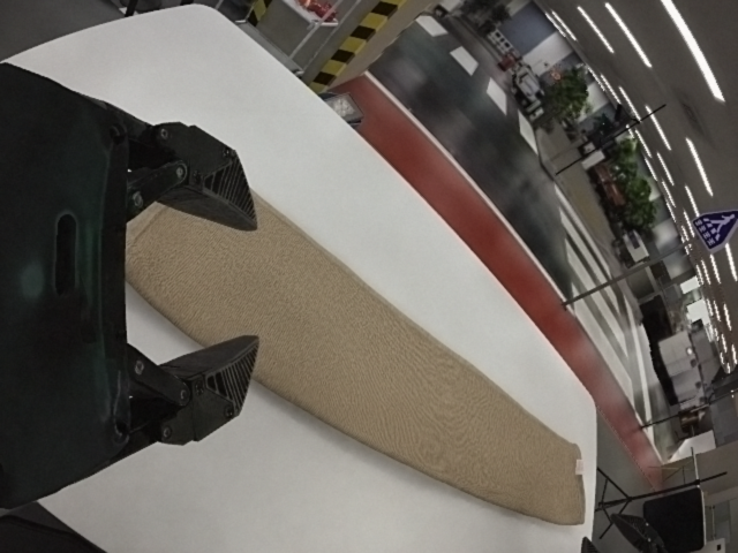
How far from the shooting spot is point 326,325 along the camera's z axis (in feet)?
1.14

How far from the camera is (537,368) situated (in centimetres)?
61.7

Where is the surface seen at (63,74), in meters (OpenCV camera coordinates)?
(-0.326, -0.216, 0.256)

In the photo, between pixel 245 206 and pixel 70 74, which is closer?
pixel 245 206

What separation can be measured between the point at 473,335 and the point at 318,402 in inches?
11.58

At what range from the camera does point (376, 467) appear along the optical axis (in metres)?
0.32

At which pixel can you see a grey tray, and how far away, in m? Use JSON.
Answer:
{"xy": [347, 118], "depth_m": 1.962}

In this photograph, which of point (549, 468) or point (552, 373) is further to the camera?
point (552, 373)

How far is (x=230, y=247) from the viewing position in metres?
0.31

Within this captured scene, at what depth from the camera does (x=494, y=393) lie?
47.9cm

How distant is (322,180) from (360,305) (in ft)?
0.56

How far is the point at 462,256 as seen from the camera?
0.60 metres

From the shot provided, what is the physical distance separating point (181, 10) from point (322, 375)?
0.56 meters

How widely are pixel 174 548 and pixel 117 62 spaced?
1.582 ft

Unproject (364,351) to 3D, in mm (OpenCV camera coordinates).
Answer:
(-4, 75, 363)

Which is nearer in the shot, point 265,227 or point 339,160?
point 265,227

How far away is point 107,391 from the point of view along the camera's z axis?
0.211 feet

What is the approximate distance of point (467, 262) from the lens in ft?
1.96

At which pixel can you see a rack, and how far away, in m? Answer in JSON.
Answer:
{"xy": [294, 6], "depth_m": 1.424}
